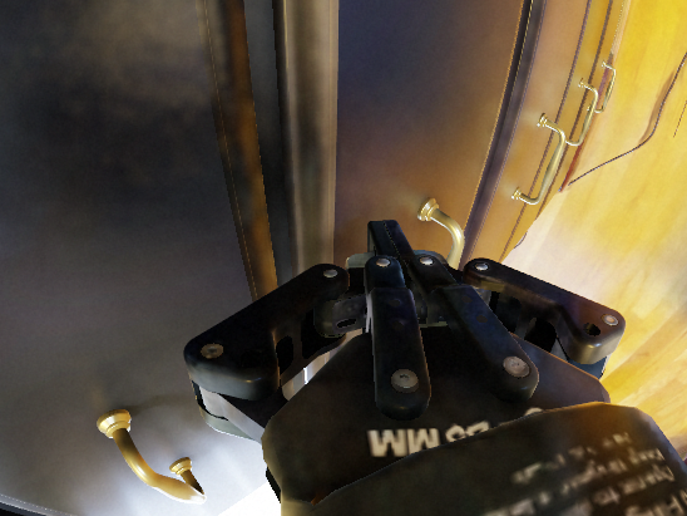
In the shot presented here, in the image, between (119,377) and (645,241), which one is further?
(645,241)

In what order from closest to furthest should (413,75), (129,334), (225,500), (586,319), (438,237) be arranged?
(586,319) → (129,334) → (413,75) → (438,237) → (225,500)

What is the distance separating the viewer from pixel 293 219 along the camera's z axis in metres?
0.158

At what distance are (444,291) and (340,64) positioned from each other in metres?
0.080

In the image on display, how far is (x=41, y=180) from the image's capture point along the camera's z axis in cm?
6.9

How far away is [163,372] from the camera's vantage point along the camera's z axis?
145 millimetres

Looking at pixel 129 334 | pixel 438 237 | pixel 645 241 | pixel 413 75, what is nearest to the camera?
pixel 129 334

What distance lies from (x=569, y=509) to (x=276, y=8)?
12.8 centimetres

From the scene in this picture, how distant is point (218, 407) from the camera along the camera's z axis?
0.088 meters

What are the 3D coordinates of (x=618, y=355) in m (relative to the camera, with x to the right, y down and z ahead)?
(0.952, 0.359, 1.061)

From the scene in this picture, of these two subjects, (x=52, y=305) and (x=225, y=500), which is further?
(x=225, y=500)

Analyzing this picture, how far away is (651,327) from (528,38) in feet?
3.781

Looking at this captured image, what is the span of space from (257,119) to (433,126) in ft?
0.341

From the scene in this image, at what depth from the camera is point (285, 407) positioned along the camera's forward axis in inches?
3.01

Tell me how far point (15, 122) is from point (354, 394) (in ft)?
0.312

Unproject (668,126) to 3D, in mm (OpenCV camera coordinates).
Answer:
(786, -281, 639)

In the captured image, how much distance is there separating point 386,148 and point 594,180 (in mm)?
984

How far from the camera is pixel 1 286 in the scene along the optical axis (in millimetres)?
73

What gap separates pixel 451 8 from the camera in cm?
14.0

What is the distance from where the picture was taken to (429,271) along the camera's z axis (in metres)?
0.122

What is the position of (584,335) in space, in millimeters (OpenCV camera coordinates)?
(66, 23, 89)

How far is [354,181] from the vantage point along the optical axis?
163 millimetres

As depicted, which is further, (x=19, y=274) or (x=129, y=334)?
(x=129, y=334)
